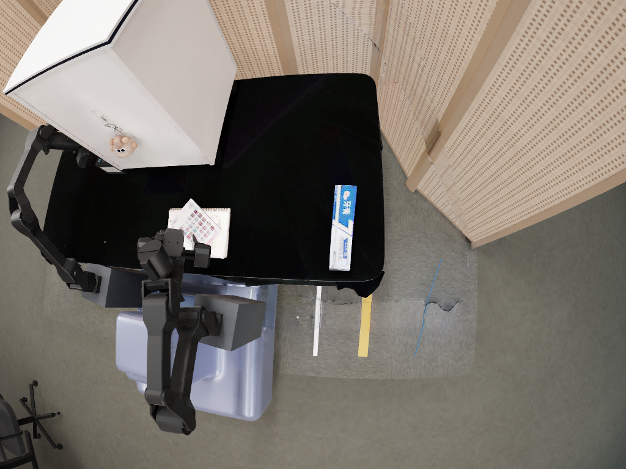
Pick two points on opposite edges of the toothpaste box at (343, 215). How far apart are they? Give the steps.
Actual size ~ 23.3 cm
Edges: (338, 270), (346, 185)
Size in pixels = sqrt((346 - 338)**2 + (270 - 185)**2) = 85 px
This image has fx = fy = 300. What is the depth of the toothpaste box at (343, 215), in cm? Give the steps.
Depth = focal length * actual size / size in pixels = 300 * 23.3 / 85 = 82.2 cm
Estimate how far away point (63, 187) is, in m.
0.96
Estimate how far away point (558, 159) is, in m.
0.62
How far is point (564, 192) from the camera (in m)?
0.68
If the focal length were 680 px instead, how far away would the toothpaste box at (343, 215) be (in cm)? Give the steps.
Depth = focal length * actual size / size in pixels = 680 * 23.3 / 85 = 186.4 cm
